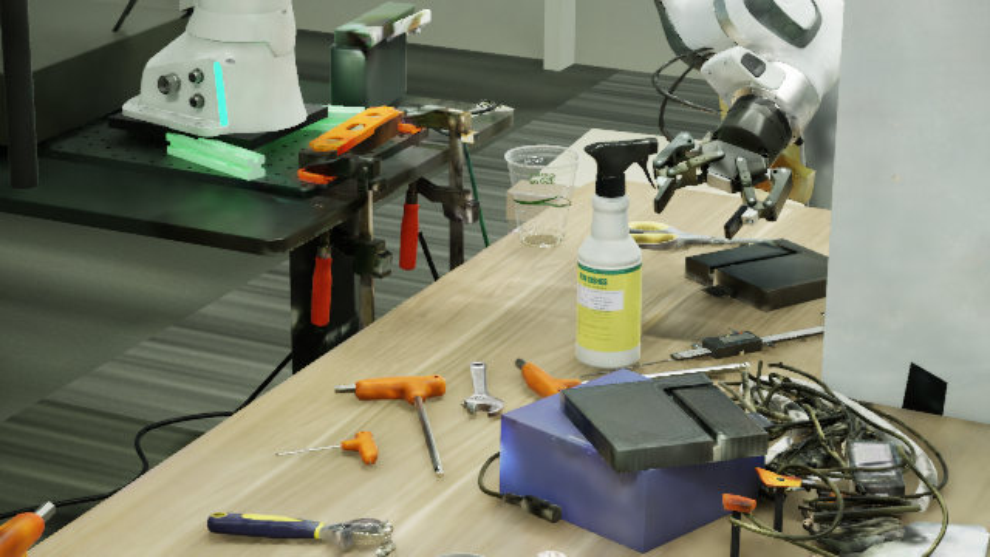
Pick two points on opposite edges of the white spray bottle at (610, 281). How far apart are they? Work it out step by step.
Actual size ≈ 6.9 cm
Edge pixels: (577, 280), (641, 282)
Size in the image = √((641 - 577)² + (282 - 280)²) = 64 px
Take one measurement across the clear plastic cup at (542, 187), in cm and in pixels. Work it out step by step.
Actual size ≈ 13.3 cm
Edge pixels: (542, 145), (542, 249)
Size in the image = 249 - 145 = 104 px
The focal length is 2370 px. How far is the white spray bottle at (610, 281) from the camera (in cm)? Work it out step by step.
Depth = focal length × actual size / size in the image = 2370 × 6.9 / 64 = 255.5 cm
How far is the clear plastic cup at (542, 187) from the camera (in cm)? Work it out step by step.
Depth = focal length × actual size / size in the image = 2370 × 13.3 / 104 = 303.1 cm
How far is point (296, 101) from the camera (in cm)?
280.9
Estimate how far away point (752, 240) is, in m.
2.94
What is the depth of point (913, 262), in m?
2.39
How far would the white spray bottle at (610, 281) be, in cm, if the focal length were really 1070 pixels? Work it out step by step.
Depth = focal length × actual size / size in the image = 1070 × 6.9 / 64 = 115.4 cm
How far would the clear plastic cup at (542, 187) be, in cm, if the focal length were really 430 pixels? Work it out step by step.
Depth = focal length × actual size / size in the image = 430 × 13.3 / 104 = 55.0 cm
